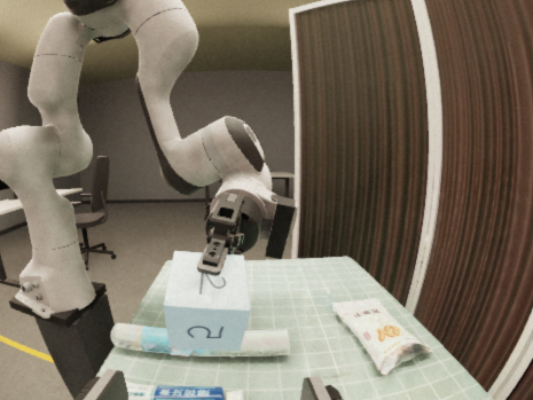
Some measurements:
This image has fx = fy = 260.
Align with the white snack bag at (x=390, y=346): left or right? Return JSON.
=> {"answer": "right"}
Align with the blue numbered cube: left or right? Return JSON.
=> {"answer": "left"}
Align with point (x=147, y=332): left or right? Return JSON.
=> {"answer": "left"}
